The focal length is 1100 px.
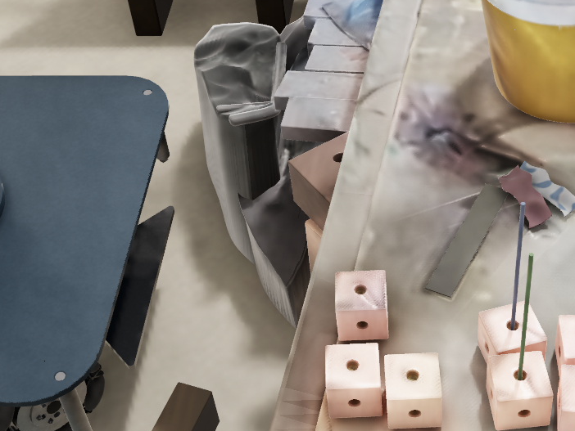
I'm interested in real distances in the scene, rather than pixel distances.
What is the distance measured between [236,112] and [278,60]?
0.142 meters

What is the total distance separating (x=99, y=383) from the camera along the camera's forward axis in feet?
4.521

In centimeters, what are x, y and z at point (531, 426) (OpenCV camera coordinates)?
(13.2, 11.4, 60.1)

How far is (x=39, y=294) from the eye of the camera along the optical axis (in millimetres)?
1249

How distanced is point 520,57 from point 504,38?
0.66 inches

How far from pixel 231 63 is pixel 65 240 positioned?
0.393 metres

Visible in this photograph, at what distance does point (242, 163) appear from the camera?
1459mm

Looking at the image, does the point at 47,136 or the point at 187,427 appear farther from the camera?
the point at 47,136

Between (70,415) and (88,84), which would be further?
(88,84)

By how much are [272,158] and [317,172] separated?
0.291m

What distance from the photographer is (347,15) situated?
4.559 ft

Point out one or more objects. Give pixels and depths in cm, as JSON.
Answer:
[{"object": "pink block", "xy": [515, 411], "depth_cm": 59.0}]

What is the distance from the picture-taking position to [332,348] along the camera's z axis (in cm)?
61.5

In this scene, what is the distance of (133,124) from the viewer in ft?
4.704

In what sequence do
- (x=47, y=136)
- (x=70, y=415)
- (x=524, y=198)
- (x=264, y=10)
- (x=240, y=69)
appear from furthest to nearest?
(x=264, y=10) > (x=240, y=69) > (x=47, y=136) > (x=70, y=415) > (x=524, y=198)

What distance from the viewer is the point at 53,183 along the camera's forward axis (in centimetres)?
137.2

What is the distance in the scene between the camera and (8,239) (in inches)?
51.71

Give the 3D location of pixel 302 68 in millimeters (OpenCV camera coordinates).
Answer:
(22, -214, 1588)
